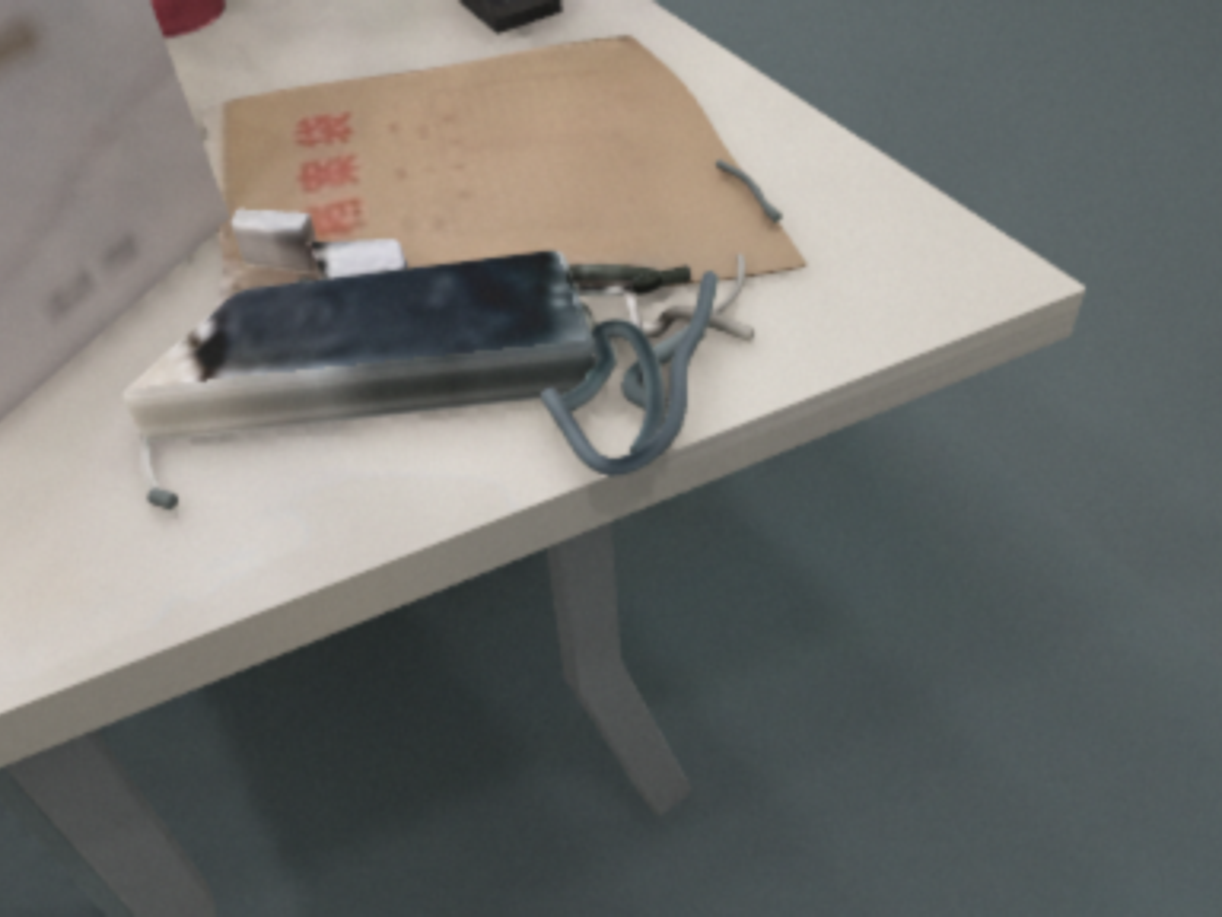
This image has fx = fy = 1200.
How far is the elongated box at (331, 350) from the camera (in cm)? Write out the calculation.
Physical size ≈ 24.8 cm
Opposite edges: (143, 374), (585, 319)
Apparent size = sqrt((585 - 143)^2 + (374 - 319)^2) = 445 px
Distance = focal length * physical size / apparent size = 1200 * 24.8 / 445 = 66.9 cm
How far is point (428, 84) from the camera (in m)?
0.927
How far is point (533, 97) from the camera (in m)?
0.913
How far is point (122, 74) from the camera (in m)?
0.708
